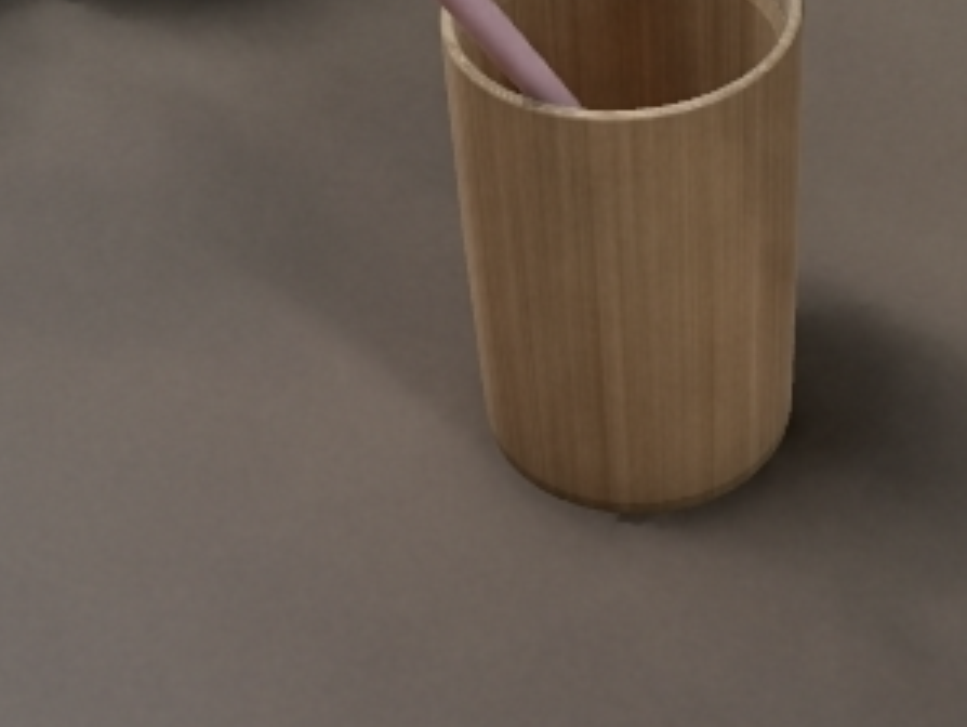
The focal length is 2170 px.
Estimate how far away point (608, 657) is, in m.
0.501
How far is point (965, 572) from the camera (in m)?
0.510
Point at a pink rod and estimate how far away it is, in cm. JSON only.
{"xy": [514, 53], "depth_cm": 44.2}
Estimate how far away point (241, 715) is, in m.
0.497
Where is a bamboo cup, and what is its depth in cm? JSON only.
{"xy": [595, 335], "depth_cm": 49.1}
